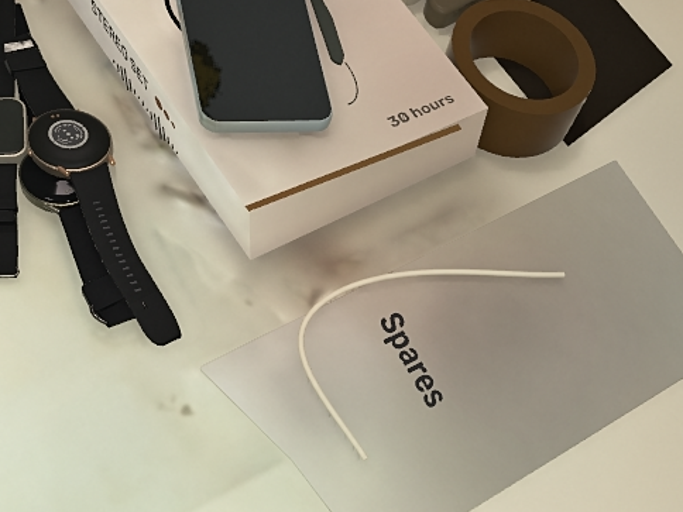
Q: Is the camera closer to point x=282, y=184 than to the brown tape roll at x=556, y=59?
A: yes
Q: Range to the blue edged phone at x=239, y=2? Answer in centimeters.
A: About 62.6 cm from the camera.
Q: How far away does point x=644, y=55 sit from the point where this was shot? Answer in centimeters.
A: 76.1 cm or so.
Q: Now find how far the brown tape roll at x=556, y=59 is from the blue edged phone at x=239, y=2. Answer in centimeters.
A: It's about 22.6 cm.
Q: Camera-to-dark round smartwatch at x=95, y=271 range? Answer in centimeters.
A: 58.3 cm.
